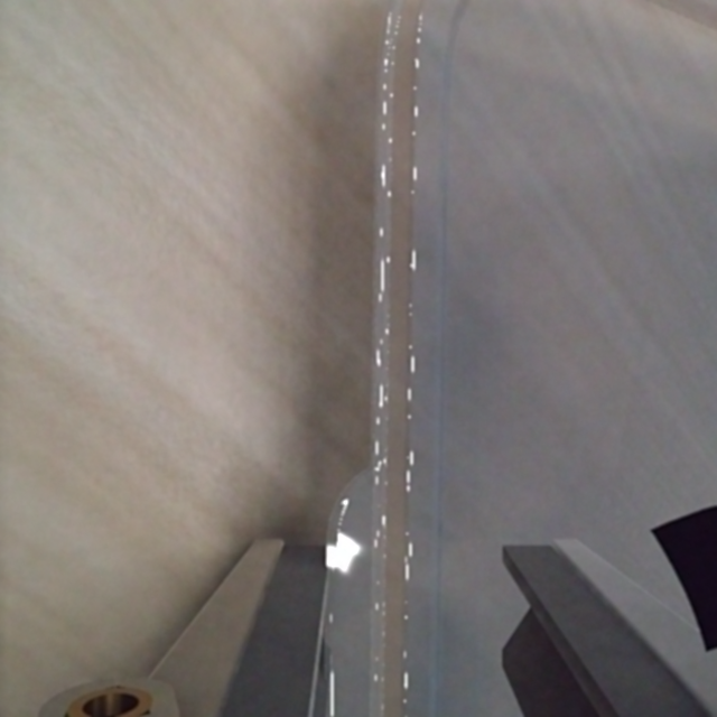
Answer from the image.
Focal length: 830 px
Query: Now determine: pixel 269,611 or pixel 340,365, which is farther from the camera?
Result: Pixel 340,365.
Query: 8 cm — is pixel 214,558 closer than that to the camera? True or false?
Result: False.
Query: In the actual world, pixel 539,551 is how far from pixel 340,365?
Result: Roughly 4.5 cm.
